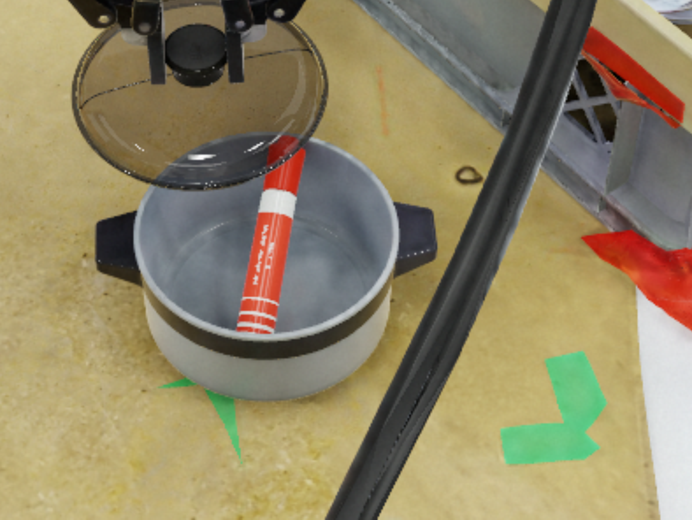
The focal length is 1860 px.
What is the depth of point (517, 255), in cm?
94.0
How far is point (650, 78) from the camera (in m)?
0.844
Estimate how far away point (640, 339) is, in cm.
90.4
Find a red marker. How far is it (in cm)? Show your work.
Location: (274, 209)
Edges: (249, 258), (284, 265)
Span in pixels = sqrt((284 - 249)^2 + (265 - 258)^2) = 36 px
Real span ≈ 1.7 cm
Distance = focal length * real span / span in pixels = 1860 * 1.7 / 36 = 87.8 cm
